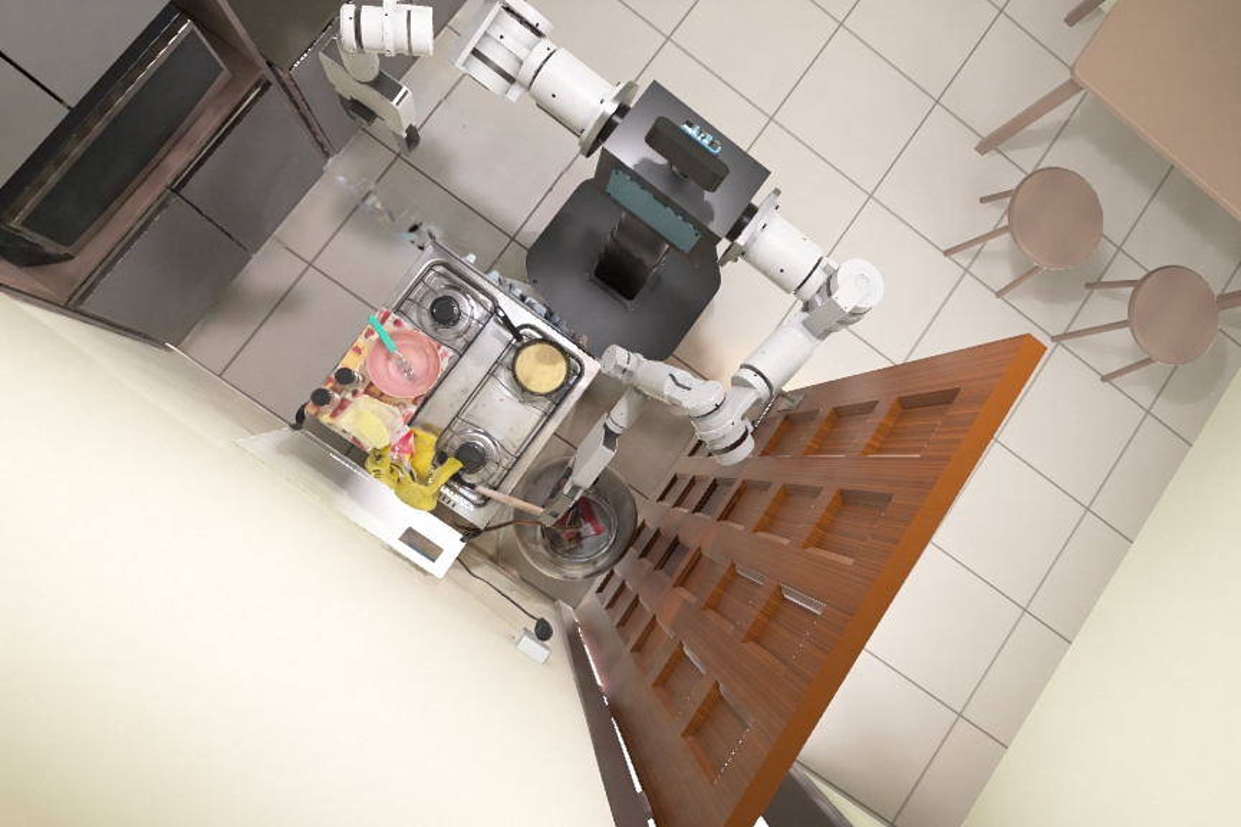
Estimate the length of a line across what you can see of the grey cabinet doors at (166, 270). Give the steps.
Physical span ~ 32.1 cm
Edges: (122, 324), (208, 221)
Span in pixels = sqrt((208 - 122)**2 + (324 - 221)**2) = 134 px
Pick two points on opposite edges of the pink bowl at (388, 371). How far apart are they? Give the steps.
Physical span ~ 16.0 cm
Edges: (366, 363), (440, 363)
Span in pixels = 440 - 366 = 74 px
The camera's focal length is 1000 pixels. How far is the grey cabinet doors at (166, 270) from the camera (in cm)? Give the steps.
Distance from the camera = focal length * physical span / span in pixels = 1000 * 32.1 / 134 = 239.6 cm
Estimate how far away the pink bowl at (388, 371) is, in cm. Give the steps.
Distance from the camera = focal length * physical span / span in pixels = 1000 * 16.0 / 74 = 216.2 cm
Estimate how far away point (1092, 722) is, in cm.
316.9
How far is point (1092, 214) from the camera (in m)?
3.111
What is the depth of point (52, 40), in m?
1.552
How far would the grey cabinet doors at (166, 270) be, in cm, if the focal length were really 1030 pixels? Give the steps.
Distance from the camera = focal length * physical span / span in pixels = 1030 * 32.1 / 134 = 246.7 cm
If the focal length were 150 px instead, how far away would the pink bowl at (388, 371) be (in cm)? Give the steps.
Distance from the camera = focal length * physical span / span in pixels = 150 * 16.0 / 74 = 32.4 cm
